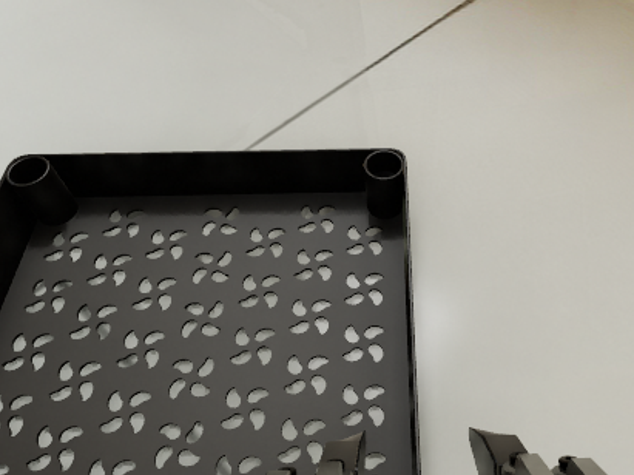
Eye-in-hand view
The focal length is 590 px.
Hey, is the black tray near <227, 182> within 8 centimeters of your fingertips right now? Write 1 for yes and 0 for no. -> 0
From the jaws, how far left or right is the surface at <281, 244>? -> 7.2 centimeters to the left, more or less.
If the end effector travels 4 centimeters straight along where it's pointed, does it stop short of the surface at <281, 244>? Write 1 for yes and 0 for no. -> 1
